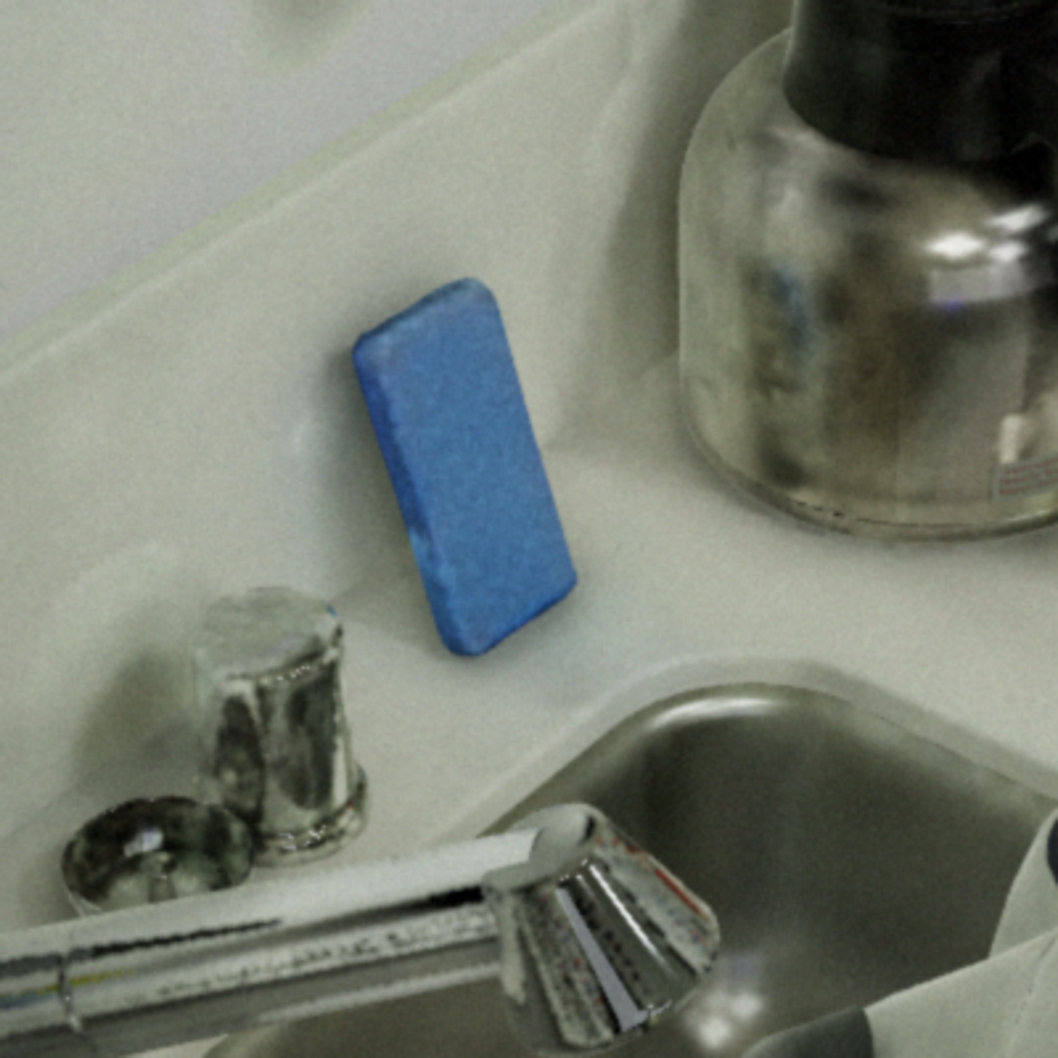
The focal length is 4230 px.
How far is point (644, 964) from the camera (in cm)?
94.8
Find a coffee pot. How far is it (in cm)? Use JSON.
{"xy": [1003, 175], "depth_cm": 129.6}
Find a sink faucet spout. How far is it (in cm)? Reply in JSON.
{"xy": [257, 961], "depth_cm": 97.9}
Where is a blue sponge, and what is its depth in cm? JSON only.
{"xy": [493, 458], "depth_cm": 128.5}
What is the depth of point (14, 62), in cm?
112.6
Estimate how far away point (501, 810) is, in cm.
125.8
